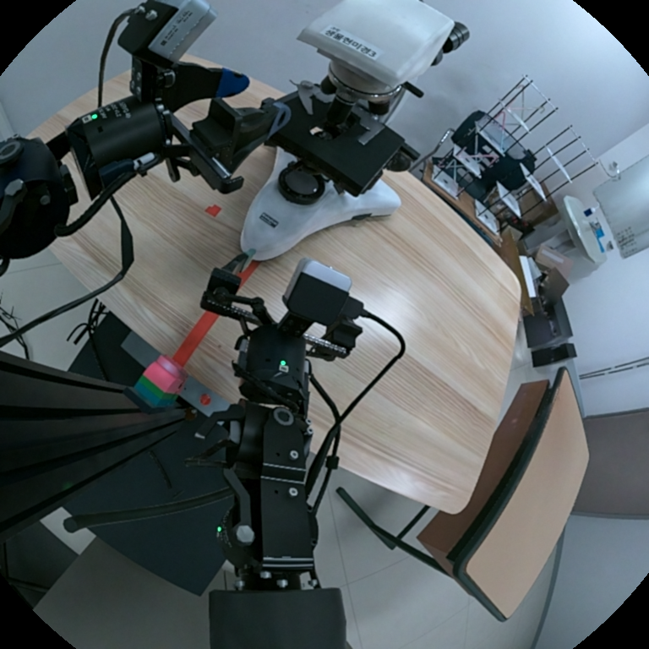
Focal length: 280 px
How far is the point at (122, 395) from where the picture was taken? [centimeters] Answer: 21.0
Please report the distance between the lens and the point at (128, 211). [centimeters] Answer: 32.8
60 cm — is the point at (392, 619) closer than that to the camera? Answer: No.
